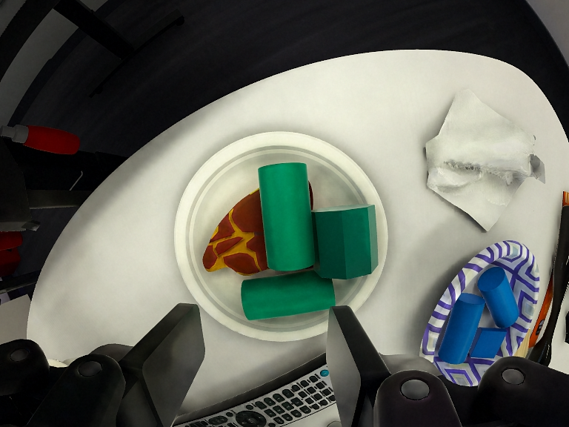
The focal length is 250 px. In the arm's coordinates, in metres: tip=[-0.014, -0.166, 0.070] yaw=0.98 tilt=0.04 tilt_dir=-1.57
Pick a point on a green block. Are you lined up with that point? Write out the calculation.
Green block: pixel (347, 225)
Where the gripper would land: (278, 261)
Error right in the image ≈ 0.039 m
Error up in the image ≈ 0.028 m
Image right, in the arm's axes = (cos(yaw), sin(yaw)) = (cos(0.98), sin(0.98)) = (0.557, 0.830)
Image up, in the arm's axes = (-sin(yaw), cos(yaw)) = (-0.830, 0.557)
Move = error right * image right + error up * image up = 0.039 * (0.557, 0.830) + 0.028 * (-0.830, 0.557) = (-0.002, 0.048) m
New position = tip + move = (-0.014, -0.166) + (-0.002, 0.048) = (-0.016, -0.118) m
Length of the move = sqrt((-0.002)^2 + 0.048^2) = 0.048 m
Lined up (within 0.02 m)? 0.048 >= 0.02, so no
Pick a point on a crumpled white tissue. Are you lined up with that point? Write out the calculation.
Crumpled white tissue: pixel (487, 181)
Where the gripper would land: (278, 261)
Error right in the image ≈ 0.186 m
Error up in the image ≈ 0.061 m
Image right, in the arm's axes = (cos(yaw), sin(yaw)) = (cos(0.98), sin(0.98)) = (0.557, 0.830)
Image up, in the arm's axes = (-sin(yaw), cos(yaw)) = (-0.830, 0.557)
Move = error right * image right + error up * image up = 0.186 * (0.557, 0.830) + 0.061 * (-0.830, 0.557) = (0.053, 0.188) m
New position = tip + move = (-0.014, -0.166) + (0.053, 0.188) = (0.039, 0.022) m
Length of the move = sqrt(0.053^2 + 0.188^2) = 0.195 m
Lined up (within 0.02 m)? 0.195 >= 0.02, so no
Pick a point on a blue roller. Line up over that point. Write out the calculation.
Blue roller: pixel (501, 300)
Where the gripper would land: (278, 261)
Error right in the image ≈ 0.194 m
Error up in the image ≈ -0.042 m
Image right, in the arm's axes = (cos(yaw), sin(yaw)) = (cos(0.98), sin(0.98)) = (0.557, 0.830)
Image up, in the arm's axes = (-sin(yaw), cos(yaw)) = (-0.830, 0.557)
Move = error right * image right + error up * image up = 0.194 * (0.557, 0.830) + (-0.042) * (-0.830, 0.557) = (0.143, 0.138) m
New position = tip + move = (-0.014, -0.166) + (0.143, 0.138) = (0.129, -0.028) m
Length of the move = sqrt(0.143^2 + 0.138^2) = 0.199 m
Lined up already (within 0.02 m)? 0.199 >= 0.02, so no
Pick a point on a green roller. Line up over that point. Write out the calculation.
Green roller: pixel (280, 205)
Where the gripper would land: (278, 261)
Error right in the image ≈ 0.003 m
Error up in the image ≈ 0.039 m
Image right, in the arm's axes = (cos(yaw), sin(yaw)) = (cos(0.98), sin(0.98)) = (0.557, 0.830)
Image up, in the arm's axes = (-sin(yaw), cos(yaw)) = (-0.830, 0.557)
Move = error right * image right + error up * image up = 0.003 * (0.557, 0.830) + 0.039 * (-0.830, 0.557) = (-0.031, 0.024) m
New position = tip + move = (-0.014, -0.166) + (-0.031, 0.024) = (-0.045, -0.142) m
Length of the move = sqrt((-0.031)^2 + 0.024^2) = 0.039 m
Lined up already (within 0.02 m)? 0.039 >= 0.02, so no
